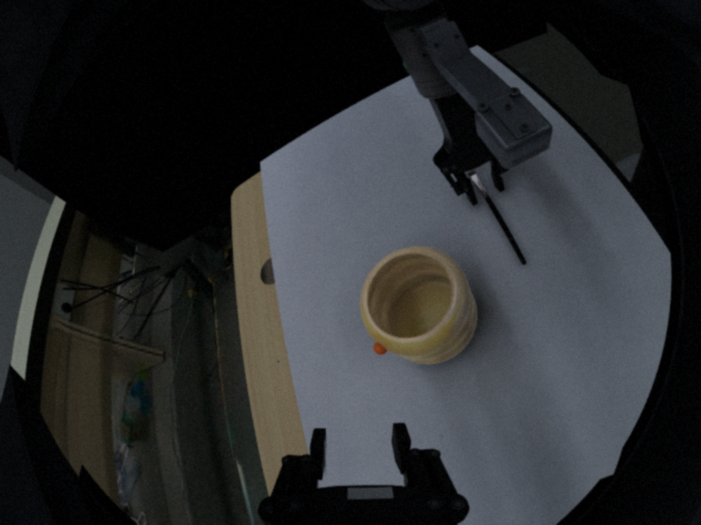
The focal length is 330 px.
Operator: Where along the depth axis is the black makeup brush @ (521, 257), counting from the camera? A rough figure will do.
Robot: 34 centimetres
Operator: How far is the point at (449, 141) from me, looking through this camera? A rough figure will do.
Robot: 33 centimetres
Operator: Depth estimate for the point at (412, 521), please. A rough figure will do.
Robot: 10 centimetres
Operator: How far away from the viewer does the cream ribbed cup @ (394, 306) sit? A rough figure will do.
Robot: 39 centimetres
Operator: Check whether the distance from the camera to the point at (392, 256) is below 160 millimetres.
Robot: no
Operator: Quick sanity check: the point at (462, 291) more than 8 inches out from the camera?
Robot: yes
